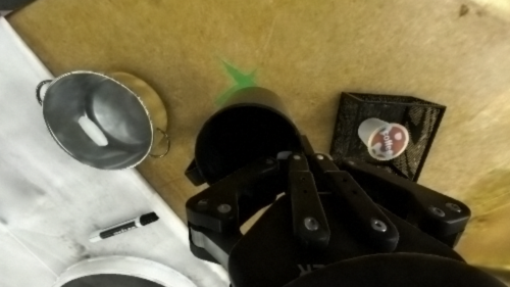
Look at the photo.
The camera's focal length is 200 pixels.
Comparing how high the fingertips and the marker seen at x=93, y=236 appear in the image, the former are higher.
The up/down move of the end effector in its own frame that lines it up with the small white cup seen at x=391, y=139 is 1.0 inches down.
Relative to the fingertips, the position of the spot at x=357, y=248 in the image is lower.
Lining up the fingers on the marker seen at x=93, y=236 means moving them 12.4 inches to the left and 8.4 inches down.
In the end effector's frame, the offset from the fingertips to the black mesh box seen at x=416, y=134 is 6.9 inches to the right, 1.0 inches down and 3.3 inches forward.
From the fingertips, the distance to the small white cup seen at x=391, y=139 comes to 5.9 inches.
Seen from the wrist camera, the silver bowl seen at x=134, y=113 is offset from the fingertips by 8.2 inches to the left.
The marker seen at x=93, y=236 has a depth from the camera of 13.2 inches.
